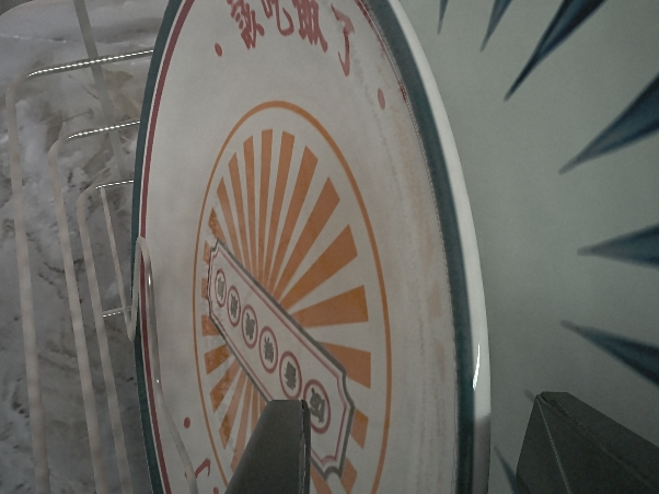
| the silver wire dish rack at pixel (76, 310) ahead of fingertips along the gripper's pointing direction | 11.3 centimeters |
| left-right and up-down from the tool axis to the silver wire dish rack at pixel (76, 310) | 8.1 centimeters left, 5.6 centimeters down |
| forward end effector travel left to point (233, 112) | 11.4 centimeters |
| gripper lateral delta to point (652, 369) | 3.9 centimeters right |
